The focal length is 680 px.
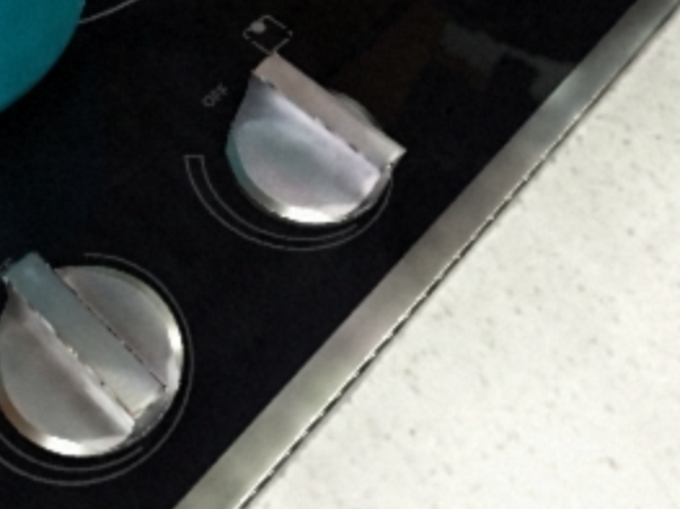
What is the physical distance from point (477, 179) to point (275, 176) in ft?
0.17

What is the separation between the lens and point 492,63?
0.21 metres

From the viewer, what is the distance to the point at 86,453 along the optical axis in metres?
0.13

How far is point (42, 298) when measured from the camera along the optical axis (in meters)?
0.12

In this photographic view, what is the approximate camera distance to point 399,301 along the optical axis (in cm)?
16.8

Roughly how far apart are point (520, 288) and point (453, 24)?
80 mm

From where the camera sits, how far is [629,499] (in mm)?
169

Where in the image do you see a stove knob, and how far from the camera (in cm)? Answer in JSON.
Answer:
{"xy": [91, 352], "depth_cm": 12.1}

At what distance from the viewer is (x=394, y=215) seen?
177 mm

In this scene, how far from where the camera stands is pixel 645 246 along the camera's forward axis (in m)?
0.20

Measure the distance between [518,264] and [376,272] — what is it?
0.125ft

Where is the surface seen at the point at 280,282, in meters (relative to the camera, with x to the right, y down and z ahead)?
(-0.015, 0.006, 0.161)

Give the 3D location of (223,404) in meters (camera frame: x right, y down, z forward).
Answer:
(-0.026, 0.032, 0.146)

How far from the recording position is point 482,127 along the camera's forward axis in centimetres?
19.6
